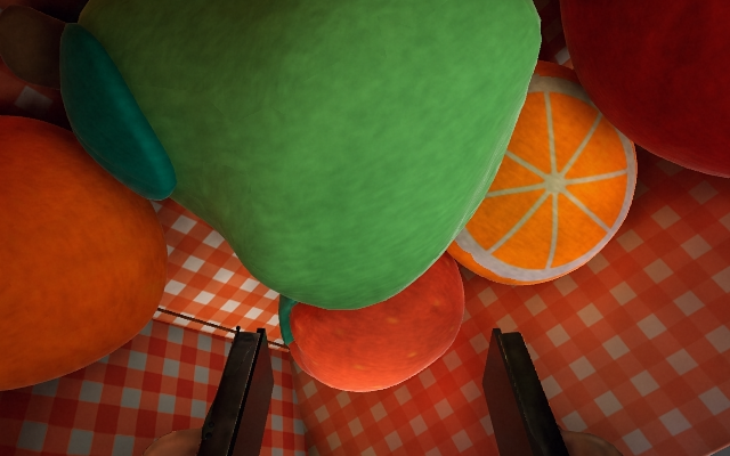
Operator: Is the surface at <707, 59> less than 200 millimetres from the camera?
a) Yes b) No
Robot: a)
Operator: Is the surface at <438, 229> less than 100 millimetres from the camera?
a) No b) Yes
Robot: b)
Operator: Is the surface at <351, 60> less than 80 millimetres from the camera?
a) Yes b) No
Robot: a)
